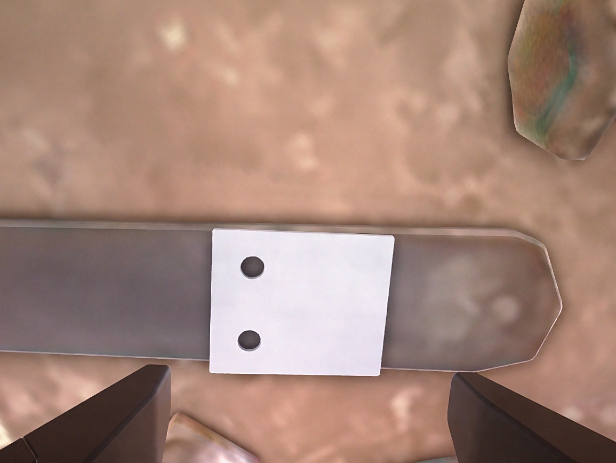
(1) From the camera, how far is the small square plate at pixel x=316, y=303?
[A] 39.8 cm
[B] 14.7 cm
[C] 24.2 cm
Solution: [B] 14.7 cm
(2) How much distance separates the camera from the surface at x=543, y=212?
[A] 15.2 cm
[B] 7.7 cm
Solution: [A] 15.2 cm
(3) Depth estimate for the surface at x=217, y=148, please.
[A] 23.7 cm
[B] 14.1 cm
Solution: [B] 14.1 cm
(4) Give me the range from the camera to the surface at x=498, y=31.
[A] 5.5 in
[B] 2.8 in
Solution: [A] 5.5 in
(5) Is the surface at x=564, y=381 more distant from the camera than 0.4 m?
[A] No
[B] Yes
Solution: [A] No
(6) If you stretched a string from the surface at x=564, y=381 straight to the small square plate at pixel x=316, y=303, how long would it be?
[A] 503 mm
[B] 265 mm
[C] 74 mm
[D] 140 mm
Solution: [C] 74 mm
